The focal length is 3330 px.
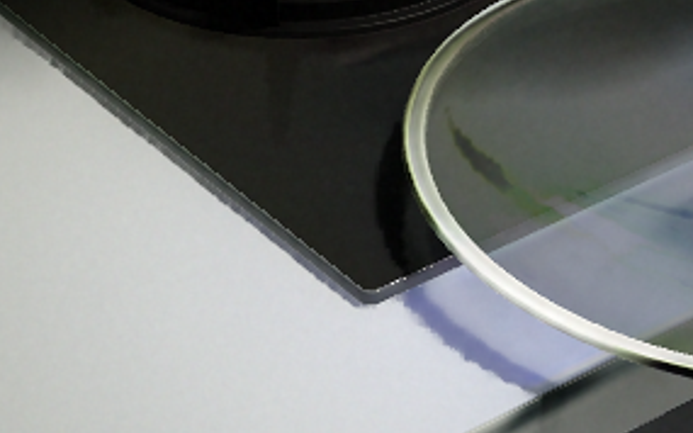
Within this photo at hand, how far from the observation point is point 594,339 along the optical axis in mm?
1277

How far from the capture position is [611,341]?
1.28 metres

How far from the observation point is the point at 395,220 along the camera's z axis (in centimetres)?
138.1

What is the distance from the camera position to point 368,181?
4.607ft

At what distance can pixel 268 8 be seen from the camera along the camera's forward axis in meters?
1.49

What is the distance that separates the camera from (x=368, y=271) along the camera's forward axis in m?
1.35

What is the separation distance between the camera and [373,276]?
1349mm

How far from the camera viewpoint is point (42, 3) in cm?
152.8
